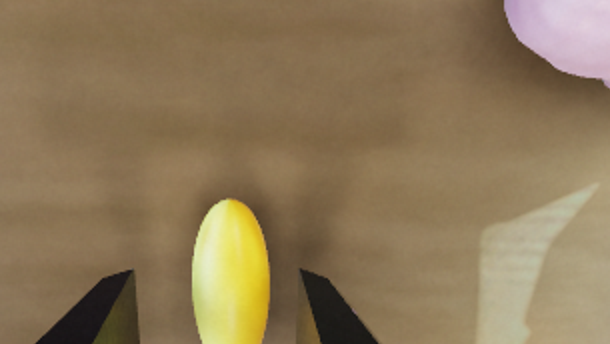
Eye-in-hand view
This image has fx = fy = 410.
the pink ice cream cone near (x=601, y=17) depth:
89 mm
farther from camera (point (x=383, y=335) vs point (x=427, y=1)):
point (x=383, y=335)
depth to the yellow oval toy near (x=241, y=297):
109 mm
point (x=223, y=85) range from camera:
113 mm
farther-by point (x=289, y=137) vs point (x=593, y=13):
32 mm
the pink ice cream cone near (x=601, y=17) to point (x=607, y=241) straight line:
84 mm
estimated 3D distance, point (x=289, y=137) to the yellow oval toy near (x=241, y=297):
46 mm
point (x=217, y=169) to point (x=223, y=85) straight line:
25 mm
